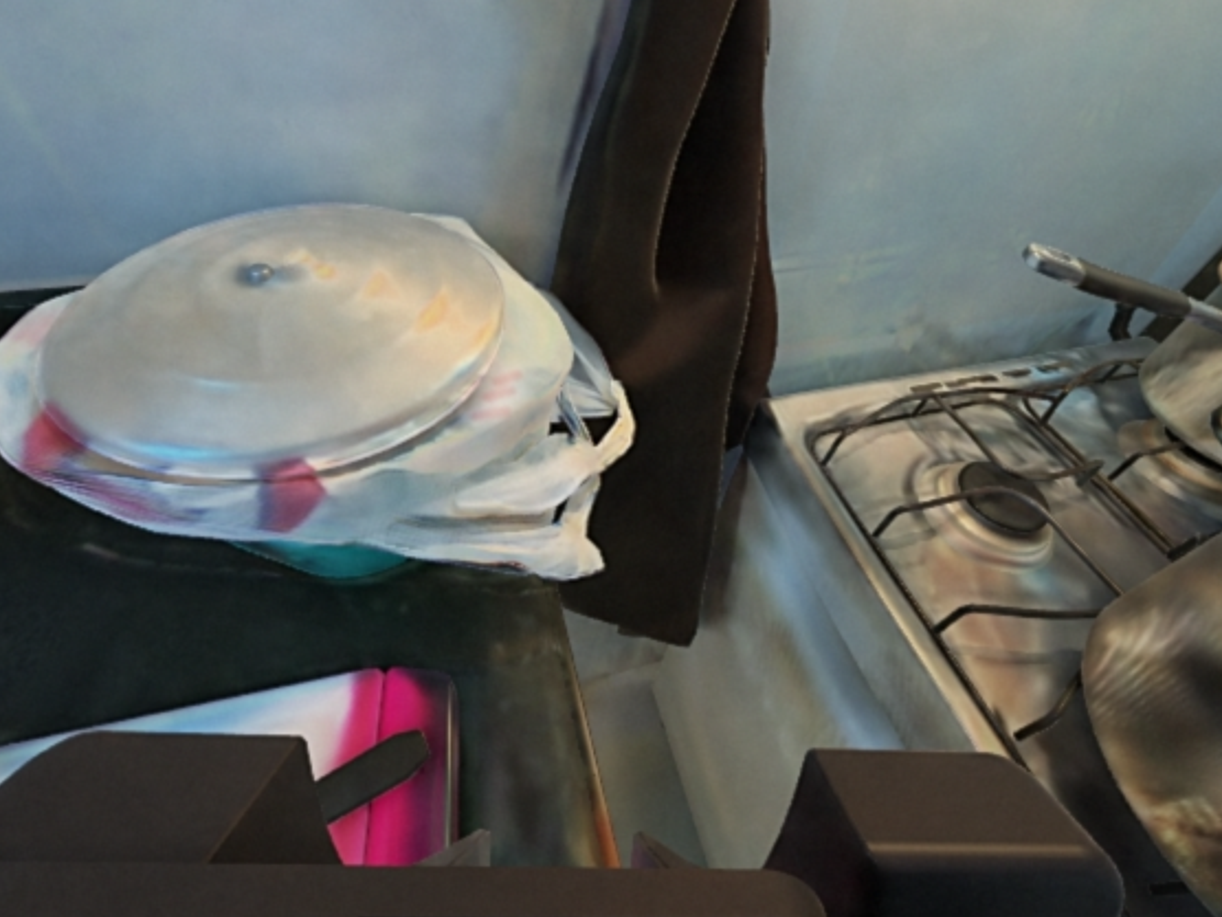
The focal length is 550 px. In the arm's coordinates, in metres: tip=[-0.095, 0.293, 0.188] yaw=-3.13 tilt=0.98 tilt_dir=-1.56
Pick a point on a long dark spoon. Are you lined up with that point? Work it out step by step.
Long dark spoon: at (379, 775)
Going straight down, the gripper lands at: (560, 891)
Offset right in the picture ≈ -0.081 m
Offset up in the picture ≈ 0.036 m
Picture right, in the arm's axes = (cos(yaw), sin(yaw)) = (cos(-3.13), sin(-3.13)) = (-1.000, -0.012)
Picture up, in the arm's axes = (-sin(yaw), cos(yaw)) = (0.012, -1.000)
Move = offset right × picture right + offset up × picture up = -0.081 × (-1.000, -0.012) + 0.036 × (0.012, -1.000) = (0.081, -0.035) m
New position = tip + move = (-0.095, 0.293) + (0.081, -0.035) = (-0.014, 0.258) m
Distance to move = √(0.081² + (-0.035)²) = 0.088 m
Lined up (within 0.02 m)? 0.088 ≥ 0.02, so no
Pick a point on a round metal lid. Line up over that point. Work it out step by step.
Round metal lid: at (313, 315)
Going straight down, the gripper lands at: (560, 891)
Offset right in the picture ≈ -0.112 m
Offset up in the picture ≈ 0.165 m
Picture right, in the arm's axes = (cos(yaw), sin(yaw)) = (cos(-3.13), sin(-3.13)) = (-1.000, -0.012)
Picture up, in the arm's axes = (-sin(yaw), cos(yaw)) = (0.012, -1.000)
Move = offset right × picture right + offset up × picture up = -0.112 × (-1.000, -0.012) + 0.165 × (0.012, -1.000) = (0.114, -0.164) m
New position = tip + move = (-0.095, 0.293) + (0.114, -0.164) = (0.019, 0.129) m
Distance to move = √(0.114² + (-0.164)²) = 0.200 m
Lined up before the move (within 0.02 m)? 0.200 ≥ 0.02, so no
